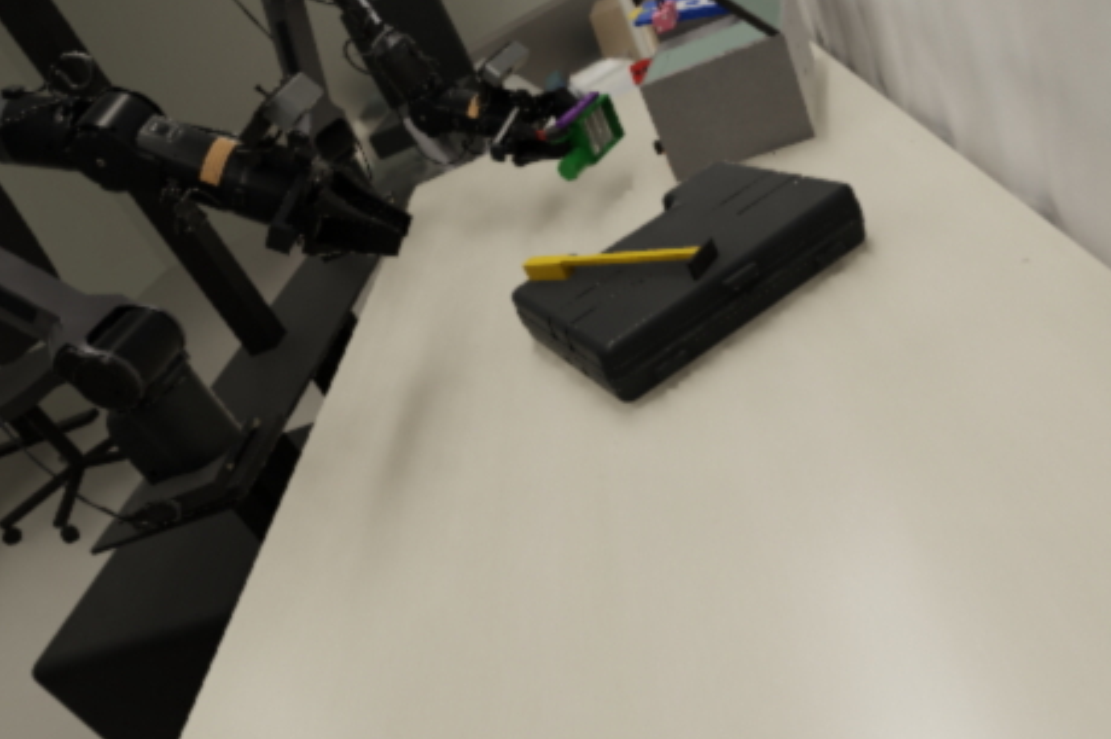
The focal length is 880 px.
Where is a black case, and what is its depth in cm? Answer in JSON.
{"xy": [653, 334], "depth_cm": 69.0}
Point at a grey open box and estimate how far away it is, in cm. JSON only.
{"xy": [730, 54], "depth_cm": 96.6}
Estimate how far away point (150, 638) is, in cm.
115.6
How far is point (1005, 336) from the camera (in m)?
0.59
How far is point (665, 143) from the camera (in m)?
1.04
